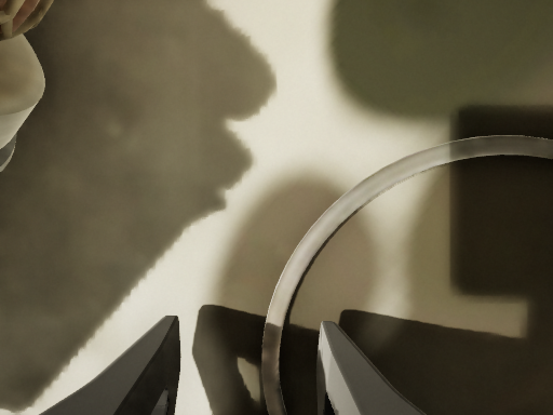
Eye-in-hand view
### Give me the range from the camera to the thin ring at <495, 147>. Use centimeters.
11.3cm.

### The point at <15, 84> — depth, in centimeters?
About 7.5cm.

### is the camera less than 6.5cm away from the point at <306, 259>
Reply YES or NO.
NO

